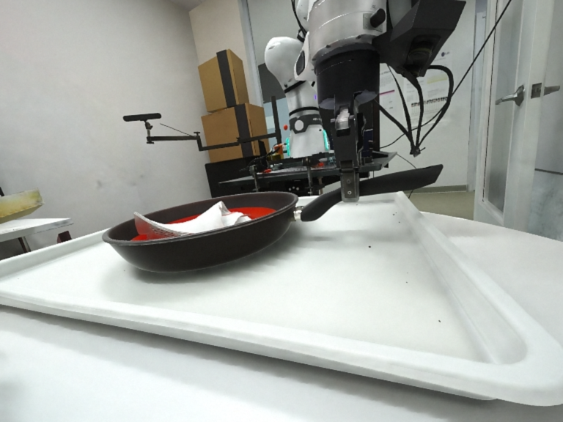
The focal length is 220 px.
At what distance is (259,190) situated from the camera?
741 mm

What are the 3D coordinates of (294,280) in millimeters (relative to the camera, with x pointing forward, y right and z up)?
(226, 13, -73)

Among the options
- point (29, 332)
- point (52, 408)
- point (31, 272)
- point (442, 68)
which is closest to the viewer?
point (52, 408)

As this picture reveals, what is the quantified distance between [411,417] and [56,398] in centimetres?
20.8

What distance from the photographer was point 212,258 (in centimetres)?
26.2

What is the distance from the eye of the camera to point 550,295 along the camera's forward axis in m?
0.16

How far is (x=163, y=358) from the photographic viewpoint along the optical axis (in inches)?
6.17

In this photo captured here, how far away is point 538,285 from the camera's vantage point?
0.17 metres

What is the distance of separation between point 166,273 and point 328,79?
315 mm

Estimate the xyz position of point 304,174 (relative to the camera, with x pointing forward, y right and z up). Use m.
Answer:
(0.665, 0.071, 0.111)

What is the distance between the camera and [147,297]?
235 mm

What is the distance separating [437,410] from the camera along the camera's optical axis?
0.340 feet

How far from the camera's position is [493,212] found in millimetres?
1413

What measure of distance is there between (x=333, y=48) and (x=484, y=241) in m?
0.28

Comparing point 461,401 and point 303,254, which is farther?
point 303,254

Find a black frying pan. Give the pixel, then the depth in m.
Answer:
(221, 245), 0.256 m

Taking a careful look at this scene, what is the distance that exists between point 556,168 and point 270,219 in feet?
5.64

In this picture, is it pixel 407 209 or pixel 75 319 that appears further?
pixel 407 209
